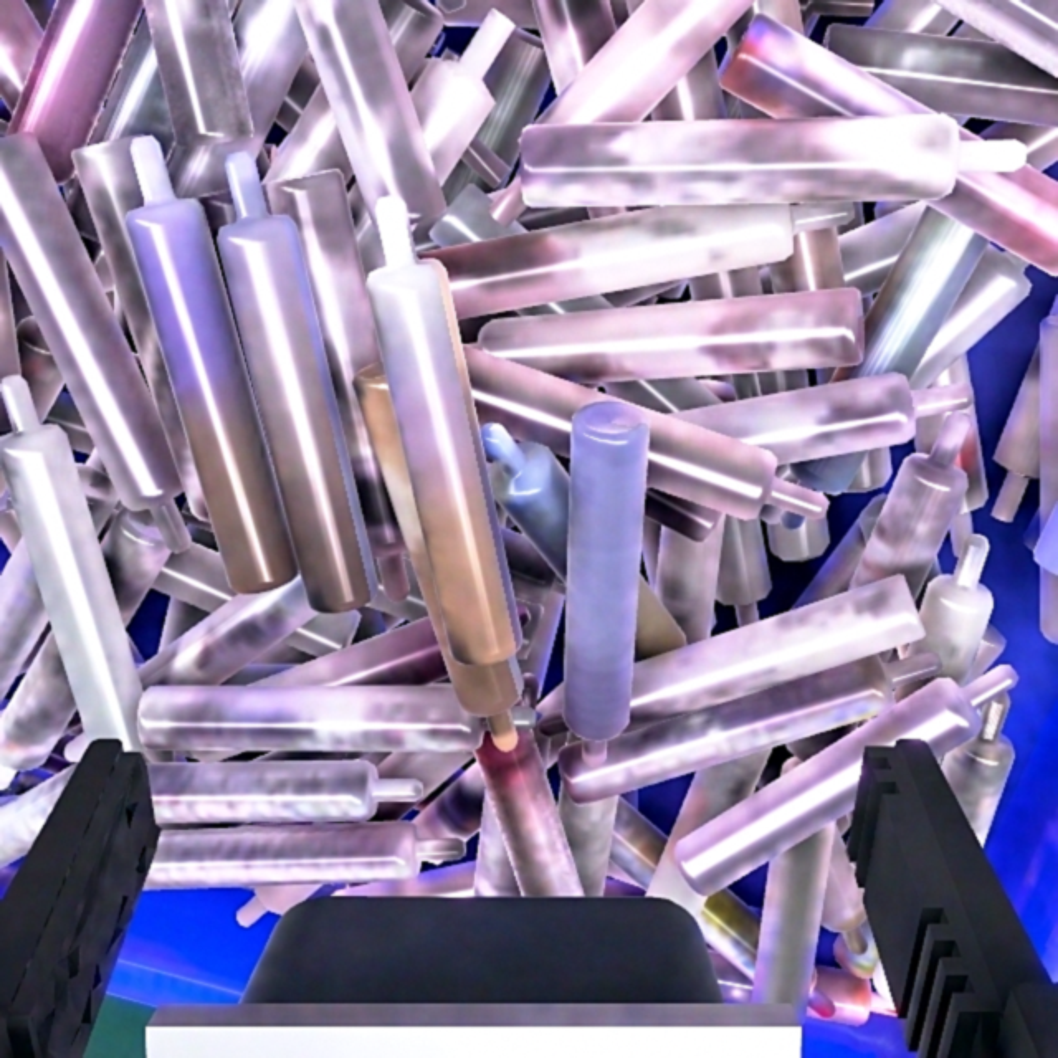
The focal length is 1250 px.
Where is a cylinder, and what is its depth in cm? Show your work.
Position in the image: (655, 678)
Edges: (750, 623), (771, 686)
Size in the image = √((771 - 750)² + (686 - 623)²) = 66 px
Physical size ≈ 1.1 cm
Distance = focal length · physical size / size in the image = 1250 · 1.1 / 66 = 20.8 cm
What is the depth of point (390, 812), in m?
0.23
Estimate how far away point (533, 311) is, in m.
0.19
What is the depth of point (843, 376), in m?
0.19
